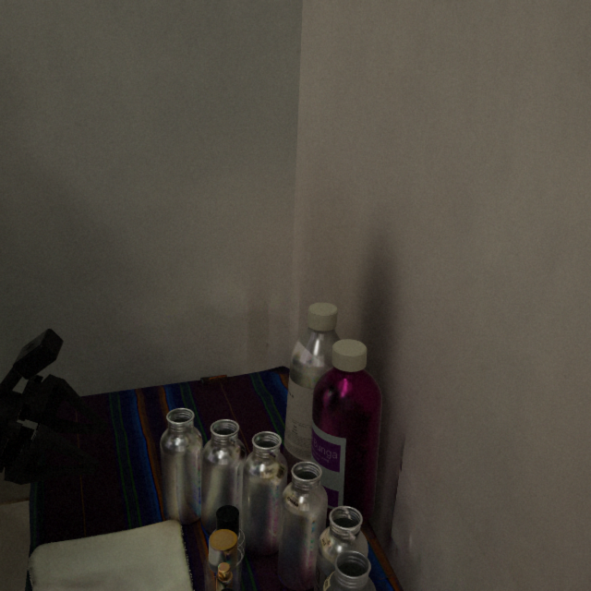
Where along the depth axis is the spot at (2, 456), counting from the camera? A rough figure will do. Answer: About 67 centimetres
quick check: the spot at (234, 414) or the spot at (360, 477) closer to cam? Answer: The spot at (360, 477)
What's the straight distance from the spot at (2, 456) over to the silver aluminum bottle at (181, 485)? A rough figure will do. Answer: About 24 centimetres
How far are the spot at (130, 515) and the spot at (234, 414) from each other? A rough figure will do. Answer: About 27 centimetres
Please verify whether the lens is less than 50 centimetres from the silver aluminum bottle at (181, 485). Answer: No
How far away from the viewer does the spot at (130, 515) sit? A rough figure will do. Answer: About 87 centimetres
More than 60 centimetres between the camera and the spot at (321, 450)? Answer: Yes
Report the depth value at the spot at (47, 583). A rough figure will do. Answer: About 75 centimetres
